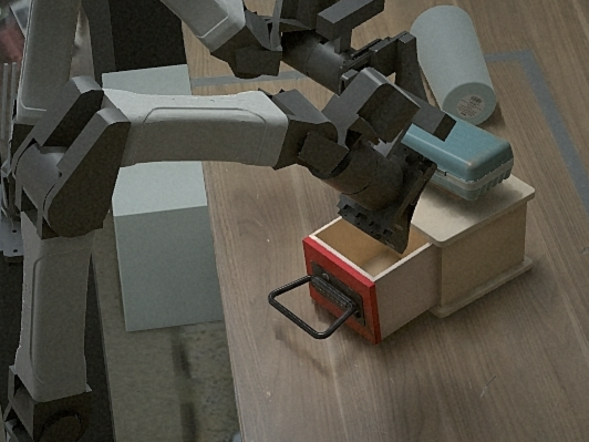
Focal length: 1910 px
Q: ok so the grey tapered cylinder at (440, 48) and pixel (171, 304), which one is further away from the camera in this shot
Tell me briefly.
A: Farther: pixel (171, 304)
Q: Compared to the drawer at (371, 296), how much farther from the lens is pixel (178, 273)? Tell me briefly.
A: Looks like 1.37 meters.
Q: Camera-to-pixel (345, 58) range? Tell me briefly.
A: Estimated at 2.23 meters.
Q: Could you estimate how far pixel (473, 141) is from the camera? Tell me briefly.
A: 2.16 meters from the camera.
Q: What's the z-distance of pixel (469, 197) from the camera? Tell me briefly.
A: 2.14 meters or so.
